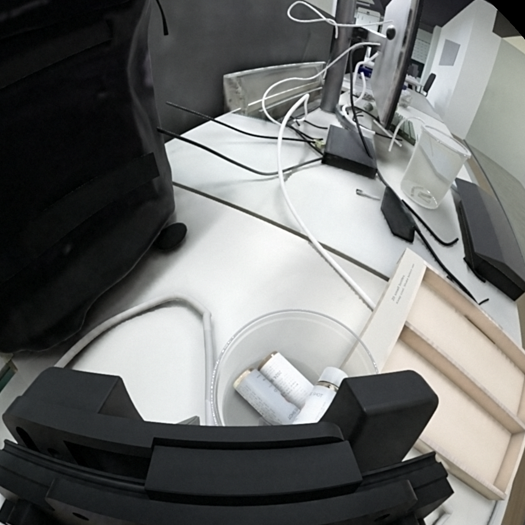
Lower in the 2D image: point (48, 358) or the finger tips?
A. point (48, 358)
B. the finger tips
B. the finger tips
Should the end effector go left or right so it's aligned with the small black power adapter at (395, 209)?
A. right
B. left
A. right
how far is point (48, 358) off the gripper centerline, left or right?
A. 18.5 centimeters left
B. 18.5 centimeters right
A. 18.5 centimeters left
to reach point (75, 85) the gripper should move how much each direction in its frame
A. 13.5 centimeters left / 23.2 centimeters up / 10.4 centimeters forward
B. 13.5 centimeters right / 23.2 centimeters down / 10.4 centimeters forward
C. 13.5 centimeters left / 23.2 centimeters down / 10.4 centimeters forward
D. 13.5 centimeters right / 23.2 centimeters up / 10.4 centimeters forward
A. 13.5 centimeters left / 23.2 centimeters up / 10.4 centimeters forward
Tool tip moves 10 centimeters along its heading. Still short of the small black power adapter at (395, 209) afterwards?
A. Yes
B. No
A. Yes
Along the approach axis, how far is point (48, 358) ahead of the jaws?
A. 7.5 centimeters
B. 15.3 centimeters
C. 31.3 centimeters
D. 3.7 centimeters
A. 7.5 centimeters
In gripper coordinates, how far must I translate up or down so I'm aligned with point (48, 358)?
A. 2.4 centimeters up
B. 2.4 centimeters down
B. 2.4 centimeters down
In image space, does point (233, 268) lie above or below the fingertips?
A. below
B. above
B. above
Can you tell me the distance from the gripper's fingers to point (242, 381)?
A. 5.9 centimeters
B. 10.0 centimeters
A. 5.9 centimeters
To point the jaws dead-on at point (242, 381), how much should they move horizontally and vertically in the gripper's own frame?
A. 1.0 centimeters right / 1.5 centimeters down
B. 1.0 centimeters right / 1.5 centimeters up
A. 1.0 centimeters right / 1.5 centimeters down
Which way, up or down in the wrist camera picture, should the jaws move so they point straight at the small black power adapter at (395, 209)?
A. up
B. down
A. up
